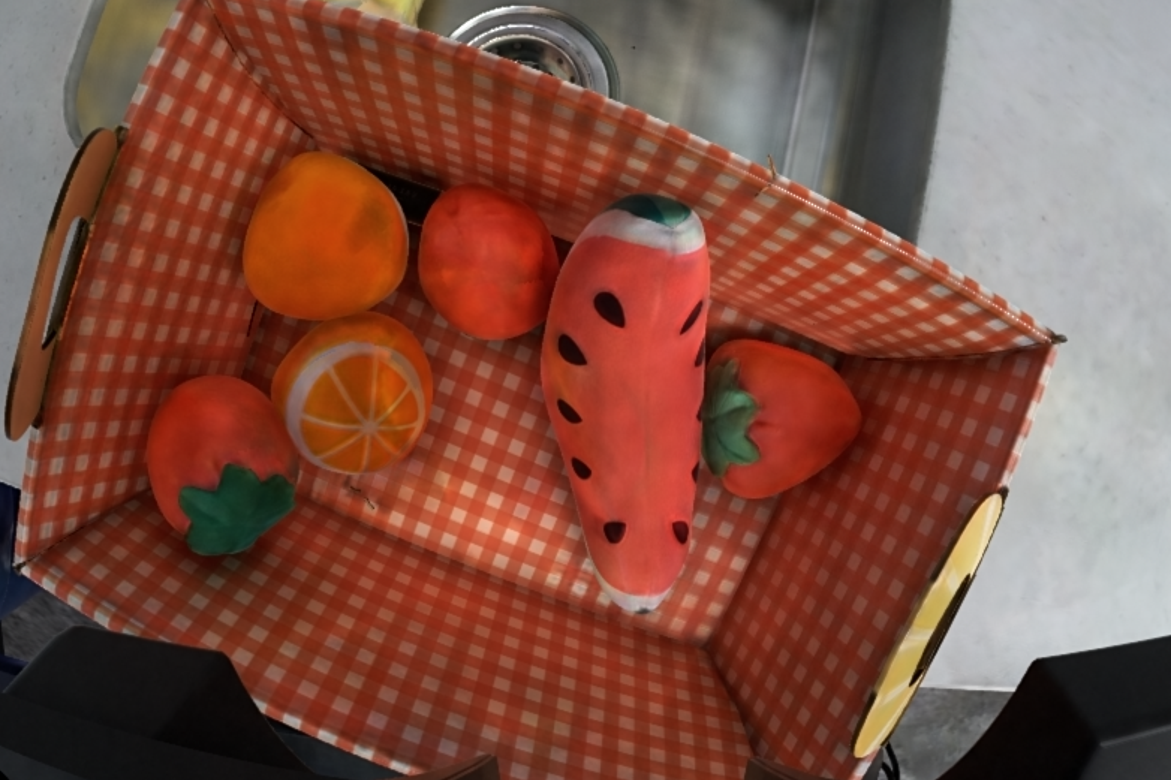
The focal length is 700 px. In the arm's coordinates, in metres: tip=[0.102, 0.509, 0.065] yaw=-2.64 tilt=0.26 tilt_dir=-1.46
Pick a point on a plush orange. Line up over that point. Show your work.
Plush orange: at (366, 397)
Where the gripper would land: (592, 591)
Offset right in the picture ~ -0.071 m
Offset up in the picture ~ 0.079 m
Picture right, in the arm's axes = (cos(yaw), sin(yaw)) = (cos(-2.64), sin(-2.64)) = (-0.877, -0.481)
Picture up, in the arm's axes = (-sin(yaw), cos(yaw)) = (0.481, -0.877)
Move = offset right * picture right + offset up * picture up = -0.071 * (-0.877, -0.481) + 0.079 * (0.481, -0.877) = (0.100, -0.035) m
Target = tip + move = (0.102, 0.509) + (0.100, -0.035) = (0.202, 0.474) m
Length of the move = sqrt(0.100**2 + (-0.035)**2) = 0.106 m
Already lined up (within 0.02 m)? 0.106 >= 0.02, so no
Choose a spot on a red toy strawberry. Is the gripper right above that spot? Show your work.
Red toy strawberry: at (208, 473)
Where the gripper would land: (592, 591)
Offset right in the picture ~ -0.115 m
Offset up in the picture ~ 0.059 m
Picture right, in the arm's axes = (cos(yaw), sin(yaw)) = (cos(-2.64), sin(-2.64)) = (-0.877, -0.481)
Picture up, in the arm's axes = (-sin(yaw), cos(yaw)) = (0.481, -0.877)
Move = offset right * picture right + offset up * picture up = -0.115 * (-0.877, -0.481) + 0.059 * (0.481, -0.877) = (0.129, 0.004) m
Target = tip + move = (0.102, 0.509) + (0.129, 0.004) = (0.231, 0.513) m
Length of the move = sqrt(0.129**2 + 0.004**2) = 0.129 m
Lined up (within 0.02 m)? 0.129 >= 0.02, so no
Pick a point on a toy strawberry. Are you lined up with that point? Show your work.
Toy strawberry: at (770, 448)
Where the gripper would land: (592, 591)
Offset right in the picture ~ 0.054 m
Offset up in the picture ~ 0.061 m
Picture right, in the arm's axes = (cos(yaw), sin(yaw)) = (cos(-2.64), sin(-2.64)) = (-0.877, -0.481)
Picture up, in the arm's axes = (-sin(yaw), cos(yaw)) = (0.481, -0.877)
Move = offset right * picture right + offset up * picture up = 0.054 * (-0.877, -0.481) + 0.061 * (0.481, -0.877) = (-0.018, -0.079) m
Target = tip + move = (0.102, 0.509) + (-0.018, -0.079) = (0.084, 0.430) m
Length of the move = sqrt((-0.018)**2 + (-0.079)**2) = 0.081 m
Lined up (within 0.02 m)? 0.081 >= 0.02, so no
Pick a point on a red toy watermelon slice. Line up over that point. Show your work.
Red toy watermelon slice: at (614, 360)
Where the gripper would land: (592, 591)
Offset right in the picture ~ 0.003 m
Offset up in the picture ~ 0.090 m
Picture right, in the arm's axes = (cos(yaw), sin(yaw)) = (cos(-2.64), sin(-2.64)) = (-0.877, -0.481)
Picture up, in the arm's axes = (-sin(yaw), cos(yaw)) = (0.481, -0.877)
Move = offset right * picture right + offset up * picture up = 0.003 * (-0.877, -0.481) + 0.090 * (0.481, -0.877) = (0.041, -0.080) m
Target = tip + move = (0.102, 0.509) + (0.041, -0.080) = (0.143, 0.429) m
Length of the move = sqrt(0.041**2 + (-0.080)**2) = 0.090 m
Already lined up (within 0.02 m)? 0.090 >= 0.02, so no
